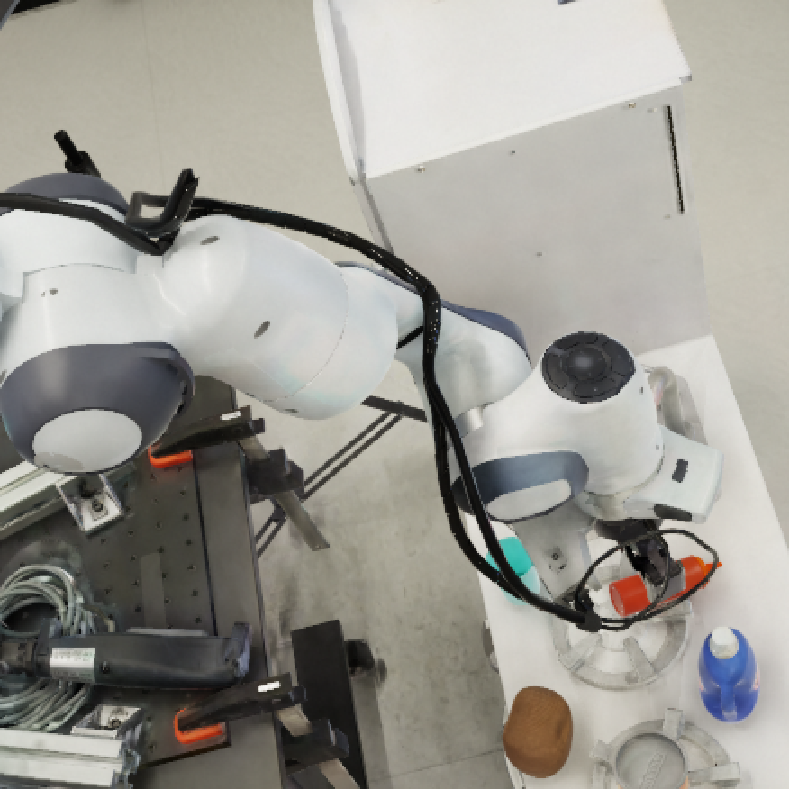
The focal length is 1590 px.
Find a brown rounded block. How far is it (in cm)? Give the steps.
Pixel: (544, 728)
Edge pixels: (525, 774), (553, 689)
Size in pixels = sqrt((553 - 525)^2 + (774 - 689)^2) = 89 px
Physical size: about 8.2 cm
Depth = focal length * physical size / size in pixels = 1590 * 8.2 / 89 = 146.5 cm
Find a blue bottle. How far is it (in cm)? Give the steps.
Pixel: (717, 683)
Edge pixels: (699, 678), (760, 673)
Size in pixels = sqrt((760 - 699)^2 + (678 - 673)^2) = 61 px
Physical size: about 5.5 cm
Depth = focal length * physical size / size in pixels = 1590 * 5.5 / 61 = 143.4 cm
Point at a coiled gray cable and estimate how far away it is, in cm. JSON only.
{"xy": [81, 616], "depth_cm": 133.5}
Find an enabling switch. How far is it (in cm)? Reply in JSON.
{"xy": [136, 654], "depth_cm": 127.1}
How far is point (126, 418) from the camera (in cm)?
99.5
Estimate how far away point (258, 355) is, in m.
1.049
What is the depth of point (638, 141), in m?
1.449
